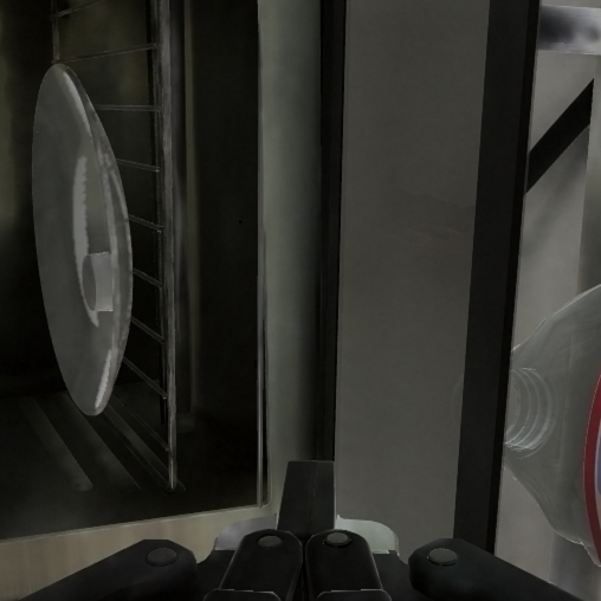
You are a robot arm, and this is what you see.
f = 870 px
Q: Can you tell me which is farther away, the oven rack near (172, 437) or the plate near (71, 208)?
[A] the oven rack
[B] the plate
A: [B]
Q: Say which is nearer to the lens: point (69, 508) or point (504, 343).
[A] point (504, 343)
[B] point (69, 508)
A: [A]
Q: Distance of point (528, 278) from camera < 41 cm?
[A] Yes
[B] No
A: [A]
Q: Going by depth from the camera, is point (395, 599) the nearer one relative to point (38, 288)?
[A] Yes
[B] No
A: [A]
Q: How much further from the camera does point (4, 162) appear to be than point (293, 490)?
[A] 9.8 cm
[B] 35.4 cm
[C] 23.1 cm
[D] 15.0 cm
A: [B]
